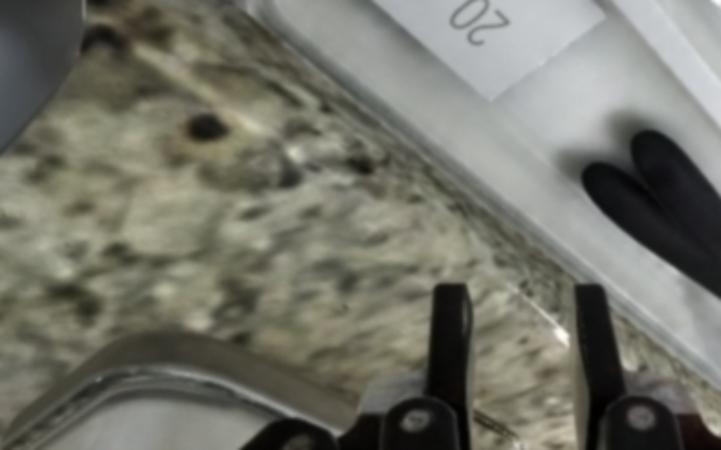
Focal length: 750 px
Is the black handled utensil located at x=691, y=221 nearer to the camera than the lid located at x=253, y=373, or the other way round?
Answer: The lid
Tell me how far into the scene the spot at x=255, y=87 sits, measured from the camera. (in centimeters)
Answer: About 17.0 cm
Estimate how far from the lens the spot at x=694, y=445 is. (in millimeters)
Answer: About 114 mm
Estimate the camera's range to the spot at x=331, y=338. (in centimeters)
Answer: About 22.6 cm
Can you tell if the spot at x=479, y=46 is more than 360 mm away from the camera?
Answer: Nope
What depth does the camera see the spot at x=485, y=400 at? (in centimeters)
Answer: About 24.4 cm
